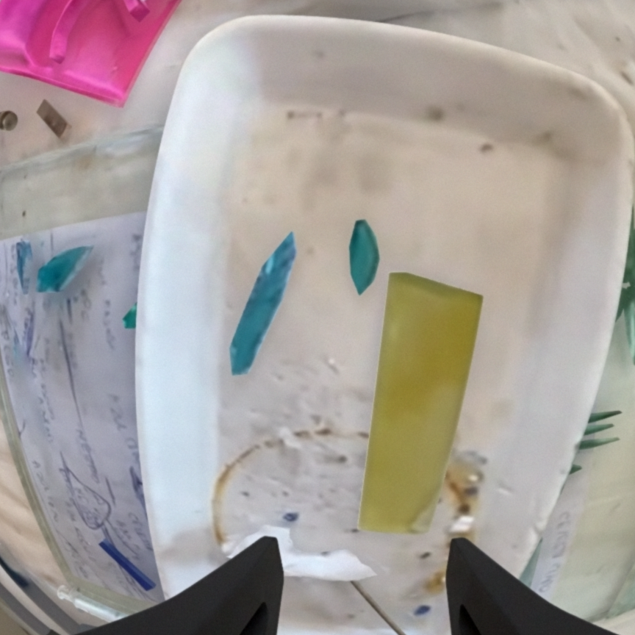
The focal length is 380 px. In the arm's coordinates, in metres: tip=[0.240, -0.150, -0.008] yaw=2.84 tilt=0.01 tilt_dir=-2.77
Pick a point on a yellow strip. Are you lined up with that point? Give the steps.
Yellow strip: at (398, 430)
Going straight down, the gripper lands at: (366, 445)
Error right in the picture ~ 0.010 m
Error up in the picture ~ 0.007 m
Picture right, in the arm's axes = (cos(yaw), sin(yaw)) = (cos(2.84), sin(2.84)) = (-0.955, 0.297)
Picture up, in the arm's axes = (-sin(yaw), cos(yaw)) = (-0.297, -0.955)
Move = error right * picture right + error up * picture up = 0.010 * (-0.955, 0.297) + 0.007 * (-0.297, -0.955) = (-0.012, -0.004) m
Goal = tip + move = (0.240, -0.150) + (-0.012, -0.004) = (0.228, -0.154) m
Length of the move = sqrt((-0.012)**2 + (-0.004)**2) = 0.013 m
Lined up (within 0.02 m)? 0.013 < 0.02, so yes
